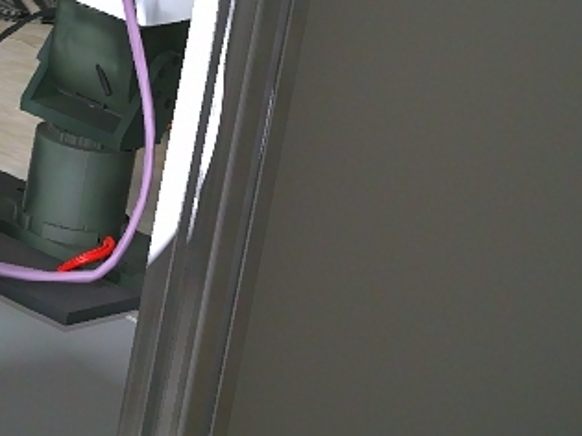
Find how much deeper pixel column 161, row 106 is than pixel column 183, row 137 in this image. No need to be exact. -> 46 cm.
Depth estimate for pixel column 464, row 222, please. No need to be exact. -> 192 cm.
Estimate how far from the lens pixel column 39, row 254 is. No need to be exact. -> 216 cm.
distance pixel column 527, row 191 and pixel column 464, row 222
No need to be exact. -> 6 cm.
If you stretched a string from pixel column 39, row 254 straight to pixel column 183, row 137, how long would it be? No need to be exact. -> 48 cm.
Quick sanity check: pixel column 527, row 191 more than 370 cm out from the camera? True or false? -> False.
